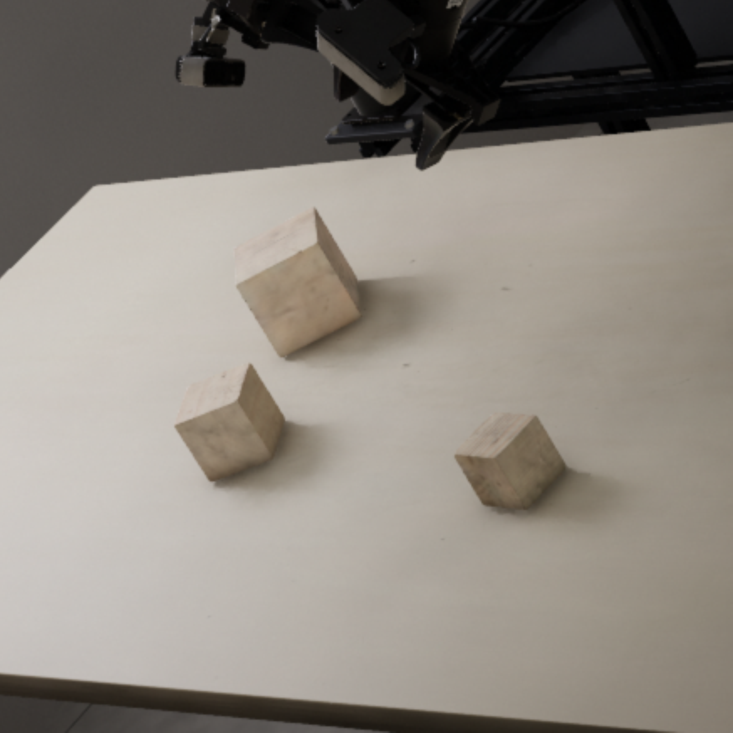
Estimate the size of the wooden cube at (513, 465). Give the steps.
Physical span ≈ 7.4 cm
Opposite edges: (485, 419), (535, 502)
Apparent span = sqrt((535 - 485)^2 + (502 - 419)^2) = 97 px
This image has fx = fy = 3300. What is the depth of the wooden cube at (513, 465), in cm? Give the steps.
Depth = focal length * physical span / apparent span = 3300 * 7.4 / 97 = 251.8 cm
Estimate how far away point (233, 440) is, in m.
2.657
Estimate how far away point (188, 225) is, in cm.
317.1
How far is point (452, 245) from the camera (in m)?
2.823
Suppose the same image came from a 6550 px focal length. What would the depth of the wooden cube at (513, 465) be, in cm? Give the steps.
Depth = focal length * physical span / apparent span = 6550 * 7.4 / 97 = 499.7 cm
